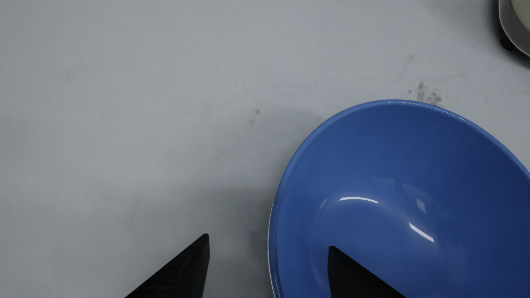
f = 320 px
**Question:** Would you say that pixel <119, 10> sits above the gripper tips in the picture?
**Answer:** yes

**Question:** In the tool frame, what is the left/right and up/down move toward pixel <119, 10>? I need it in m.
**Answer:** left by 0.097 and up by 0.098

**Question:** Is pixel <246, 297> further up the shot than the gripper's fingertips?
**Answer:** no

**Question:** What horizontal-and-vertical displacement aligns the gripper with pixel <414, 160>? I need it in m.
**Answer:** right by 0.081 and up by 0.015

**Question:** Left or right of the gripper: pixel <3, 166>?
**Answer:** left

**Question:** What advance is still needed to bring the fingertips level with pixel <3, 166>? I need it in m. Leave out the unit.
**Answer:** 0.052

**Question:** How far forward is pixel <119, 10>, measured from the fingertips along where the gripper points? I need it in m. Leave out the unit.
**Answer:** 0.125

